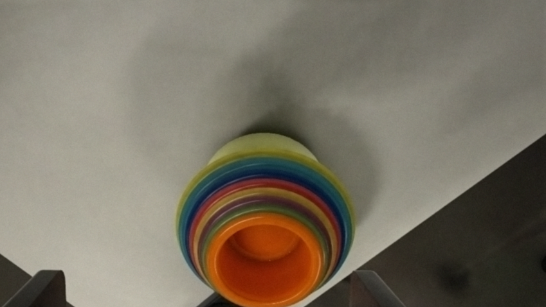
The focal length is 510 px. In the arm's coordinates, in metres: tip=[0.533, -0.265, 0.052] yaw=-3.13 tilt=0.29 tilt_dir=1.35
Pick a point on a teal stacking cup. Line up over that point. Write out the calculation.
Teal stacking cup: pixel (273, 162)
Spot straight below the gripper: (219, 191)
Gap right in the image ≈ 0.023 m
Gap up in the image ≈ 0.012 m
Image right, in the arm's axes = (cos(yaw), sin(yaw)) = (cos(-3.13), sin(-3.13)) = (-1.000, -0.012)
Image up, in the arm's axes = (-sin(yaw), cos(yaw)) = (0.012, -1.000)
Move = gap right × image right + gap up × image up = 0.023 × (-1.000, -0.012) + 0.012 × (0.012, -1.000) = (-0.023, -0.012) m
Target = tip + move = (0.533, -0.265) + (-0.023, -0.012) = (0.510, -0.277) m
Length of the move = √((-0.023)² + (-0.012)²) = 0.026 m
Already lined up (within 0.02 m)? 0.026 ≥ 0.02, so no
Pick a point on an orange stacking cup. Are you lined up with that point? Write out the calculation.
Orange stacking cup: pixel (247, 252)
Spot straight below the gripper: (219, 191)
Gap right in the image ≈ 0.013 m
Gap up in the image ≈ -0.040 m
Image right, in the arm's axes = (cos(yaw), sin(yaw)) = (cos(-3.13), sin(-3.13)) = (-1.000, -0.012)
Image up, in the arm's axes = (-sin(yaw), cos(yaw)) = (0.012, -1.000)
Move = gap right × image right + gap up × image up = 0.013 × (-1.000, -0.012) + (-0.040) × (0.012, -1.000) = (-0.013, 0.040) m
Target = tip + move = (0.533, -0.265) + (-0.013, 0.040) = (0.520, -0.225) m
Length of the move = √((-0.013)² + 0.040²) = 0.042 m
Lined up (within 0.02 m)? 0.042 ≥ 0.02, so no
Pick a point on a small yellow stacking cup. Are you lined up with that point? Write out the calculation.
Small yellow stacking cup: pixel (334, 241)
Spot straight below the gripper: (219, 191)
Gap right in the image ≈ 0.051 m
Gap up in the image ≈ -0.021 m
Image right, in the arm's axes = (cos(yaw), sin(yaw)) = (cos(-3.13), sin(-3.13)) = (-1.000, -0.012)
Image up, in the arm's axes = (-sin(yaw), cos(yaw)) = (0.012, -1.000)
Move = gap right × image right + gap up × image up = 0.051 × (-1.000, -0.012) + (-0.021) × (0.012, -1.000) = (-0.051, 0.020) m
Target = tip + move = (0.533, -0.265) + (-0.051, 0.020) = (0.482, -0.245) m
Length of the move = √((-0.051)² + 0.020²) = 0.055 m
Lined up (within 0.02 m)? 0.055 ≥ 0.02, so no
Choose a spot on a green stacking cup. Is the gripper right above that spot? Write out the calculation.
Green stacking cup: pixel (323, 244)
Spot straight below the gripper: (219, 191)
Gap right in the image ≈ 0.045 m
Gap up in the image ≈ -0.017 m
Image right, in the arm's axes = (cos(yaw), sin(yaw)) = (cos(-3.13), sin(-3.13)) = (-1.000, -0.012)
Image up, in the arm's axes = (-sin(yaw), cos(yaw)) = (0.012, -1.000)
Move = gap right × image right + gap up × image up = 0.045 × (-1.000, -0.012) + (-0.017) × (0.012, -1.000) = (-0.045, 0.016) m
Target = tip + move = (0.533, -0.265) + (-0.045, 0.016) = (0.488, -0.249) m
Length of the move = √((-0.045)² + 0.016²) = 0.048 m
Lined up (within 0.02 m)? 0.048 ≥ 0.02, so no
